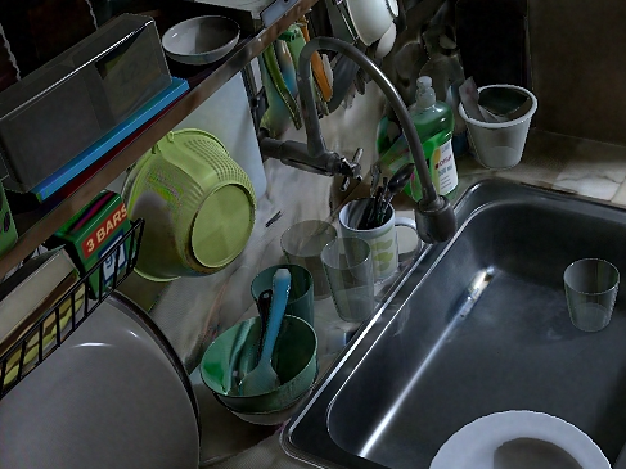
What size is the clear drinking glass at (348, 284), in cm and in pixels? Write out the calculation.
Actual size ≈ 12.3 cm
Edge pixels: (344, 236), (352, 322)
Size in pixels = √((352 - 344)² + (322 - 236)²) = 86 px
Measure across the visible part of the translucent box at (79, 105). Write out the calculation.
Actual size ≈ 9.0 cm
Edge pixels: (50, 60), (109, 151)
Size in pixels = √((109 - 50)² + (151 - 60)²) = 108 px
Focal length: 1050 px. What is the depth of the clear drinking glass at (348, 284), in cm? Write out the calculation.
Depth = focal length × actual size / size in pixels = 1050 × 12.3 / 86 = 150.2 cm
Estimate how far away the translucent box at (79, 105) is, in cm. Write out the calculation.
Depth = focal length × actual size / size in pixels = 1050 × 9.0 / 108 = 87.5 cm
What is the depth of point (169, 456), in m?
1.16
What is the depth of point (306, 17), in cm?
147.6
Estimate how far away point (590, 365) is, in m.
1.55
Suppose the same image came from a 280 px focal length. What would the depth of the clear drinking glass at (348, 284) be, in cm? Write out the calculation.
Depth = focal length × actual size / size in pixels = 280 × 12.3 / 86 = 40.0 cm
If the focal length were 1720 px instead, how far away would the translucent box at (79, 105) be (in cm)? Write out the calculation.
Depth = focal length × actual size / size in pixels = 1720 × 9.0 / 108 = 143.3 cm
